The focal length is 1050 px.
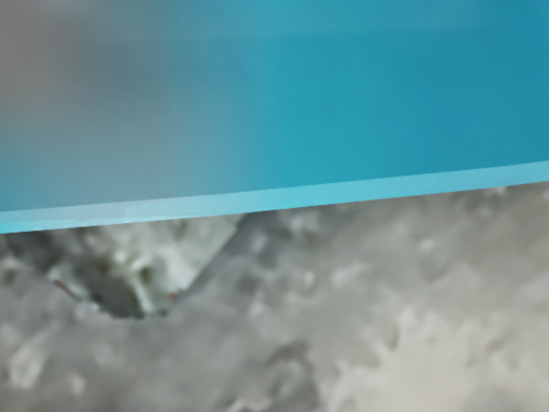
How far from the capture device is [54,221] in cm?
18.1

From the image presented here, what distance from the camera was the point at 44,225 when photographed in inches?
7.15

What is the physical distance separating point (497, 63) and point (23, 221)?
8.7 centimetres

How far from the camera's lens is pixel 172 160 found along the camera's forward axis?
0.591 ft

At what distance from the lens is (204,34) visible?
179 millimetres

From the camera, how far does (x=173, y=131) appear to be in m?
0.18

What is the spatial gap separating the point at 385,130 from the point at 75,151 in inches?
2.10

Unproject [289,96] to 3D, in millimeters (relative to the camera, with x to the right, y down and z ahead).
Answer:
(3, -19, 182)

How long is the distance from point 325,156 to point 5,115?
0.05 metres

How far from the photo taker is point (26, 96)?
17.7 cm

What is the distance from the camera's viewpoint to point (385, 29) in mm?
183

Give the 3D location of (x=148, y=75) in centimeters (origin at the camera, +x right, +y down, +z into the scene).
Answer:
(-2.1, -2.2, 17.9)

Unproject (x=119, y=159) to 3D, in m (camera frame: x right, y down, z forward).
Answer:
(-0.026, -0.008, 0.179)

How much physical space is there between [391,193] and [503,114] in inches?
0.96

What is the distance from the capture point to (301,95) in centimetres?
18.2

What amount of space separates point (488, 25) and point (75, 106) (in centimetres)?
7.3

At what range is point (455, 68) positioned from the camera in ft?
0.61
